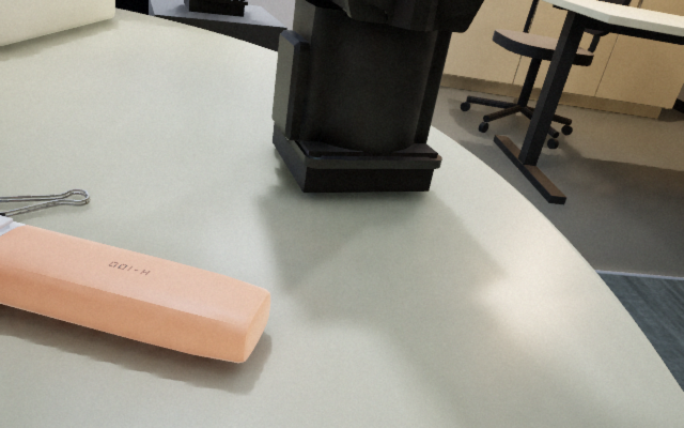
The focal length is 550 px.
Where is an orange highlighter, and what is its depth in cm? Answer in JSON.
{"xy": [47, 286], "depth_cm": 13.9}
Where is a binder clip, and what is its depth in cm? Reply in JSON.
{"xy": [59, 198], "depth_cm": 20.1}
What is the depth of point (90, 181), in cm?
22.0
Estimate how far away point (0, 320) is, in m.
0.144
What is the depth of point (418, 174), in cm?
25.1
